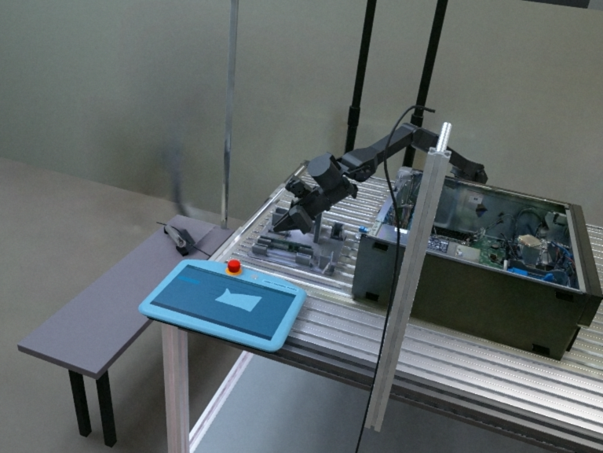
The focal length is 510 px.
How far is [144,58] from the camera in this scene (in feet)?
8.215

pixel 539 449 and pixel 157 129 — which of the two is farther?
pixel 157 129

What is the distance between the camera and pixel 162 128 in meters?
2.651

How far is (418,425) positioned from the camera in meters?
1.501

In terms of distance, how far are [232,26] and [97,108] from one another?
4.737 ft

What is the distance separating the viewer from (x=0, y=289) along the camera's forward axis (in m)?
2.073

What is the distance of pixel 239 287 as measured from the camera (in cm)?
110.5

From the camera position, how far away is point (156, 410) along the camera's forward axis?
1.639 m

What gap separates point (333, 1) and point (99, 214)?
61.32 inches

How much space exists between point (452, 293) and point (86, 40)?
2306 millimetres

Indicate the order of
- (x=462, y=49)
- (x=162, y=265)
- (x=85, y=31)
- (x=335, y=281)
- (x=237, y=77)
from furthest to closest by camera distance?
(x=85, y=31) → (x=237, y=77) → (x=462, y=49) → (x=162, y=265) → (x=335, y=281)

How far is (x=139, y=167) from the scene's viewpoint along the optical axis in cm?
281.4

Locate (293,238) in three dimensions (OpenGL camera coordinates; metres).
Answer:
(-0.022, -0.032, -1.348)

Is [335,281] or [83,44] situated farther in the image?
[83,44]

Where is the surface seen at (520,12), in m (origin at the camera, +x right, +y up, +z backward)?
(0.812, 0.789, -1.903)

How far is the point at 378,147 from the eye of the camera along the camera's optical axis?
1.243m

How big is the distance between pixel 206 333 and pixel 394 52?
1557 mm
